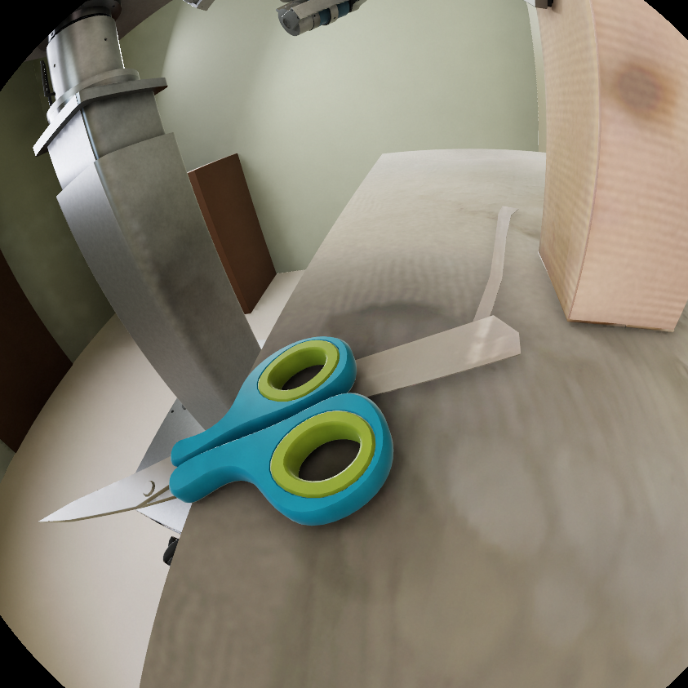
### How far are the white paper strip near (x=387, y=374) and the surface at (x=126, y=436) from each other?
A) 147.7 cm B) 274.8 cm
A

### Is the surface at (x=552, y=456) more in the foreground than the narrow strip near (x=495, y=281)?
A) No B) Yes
B

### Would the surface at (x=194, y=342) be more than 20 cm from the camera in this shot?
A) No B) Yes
B

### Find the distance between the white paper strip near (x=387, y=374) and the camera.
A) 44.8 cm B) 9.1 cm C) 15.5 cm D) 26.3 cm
B

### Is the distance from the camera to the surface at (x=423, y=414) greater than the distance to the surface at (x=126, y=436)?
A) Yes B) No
B

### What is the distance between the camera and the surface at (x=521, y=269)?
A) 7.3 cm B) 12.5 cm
B

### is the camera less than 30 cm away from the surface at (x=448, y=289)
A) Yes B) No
A

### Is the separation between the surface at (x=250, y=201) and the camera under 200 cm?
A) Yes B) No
A

